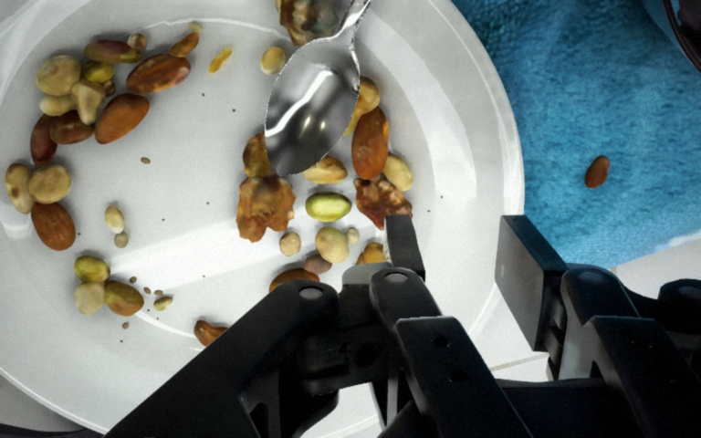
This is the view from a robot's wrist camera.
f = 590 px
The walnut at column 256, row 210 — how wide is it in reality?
roughly 2.1 cm
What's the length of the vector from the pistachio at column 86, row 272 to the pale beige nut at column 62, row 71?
roughly 7.3 cm
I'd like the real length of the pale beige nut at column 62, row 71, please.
roughly 1.5 cm
